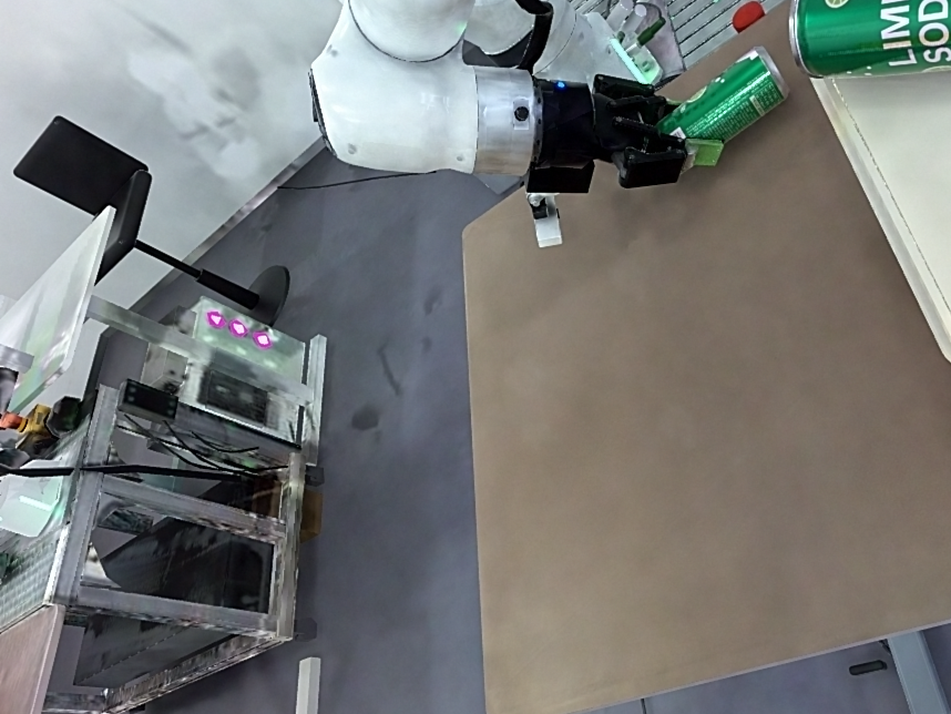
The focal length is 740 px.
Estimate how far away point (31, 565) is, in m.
1.847
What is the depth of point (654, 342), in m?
0.678
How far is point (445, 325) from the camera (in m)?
2.430
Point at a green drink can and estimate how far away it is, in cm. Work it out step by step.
Position in the image: (745, 77)
Opposite edges: (707, 84), (742, 129)
Size in the image = √((742 - 707)² + (129 - 84)²) = 57 px
Actual size ≈ 5.1 cm
Distance from the camera = focal length × actual size / size in the image = 740 × 5.1 / 57 = 66.2 cm
